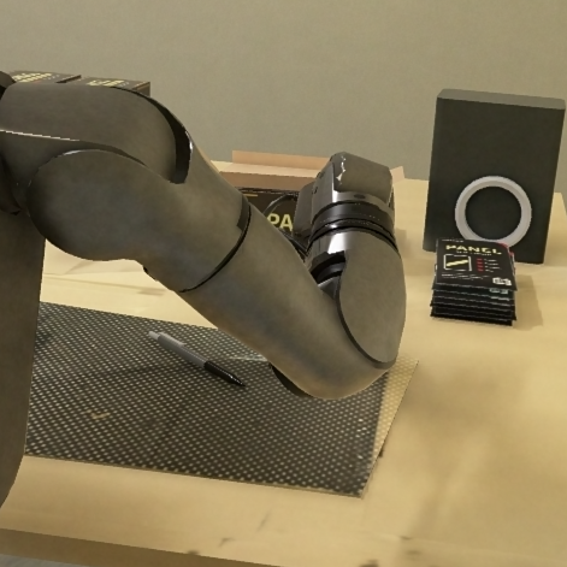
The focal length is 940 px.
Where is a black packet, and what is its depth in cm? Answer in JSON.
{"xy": [465, 271], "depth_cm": 103.3}
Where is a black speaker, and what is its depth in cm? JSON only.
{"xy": [498, 169], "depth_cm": 117.9}
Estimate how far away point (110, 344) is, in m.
0.879
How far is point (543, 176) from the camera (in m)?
1.171
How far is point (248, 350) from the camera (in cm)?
88.7
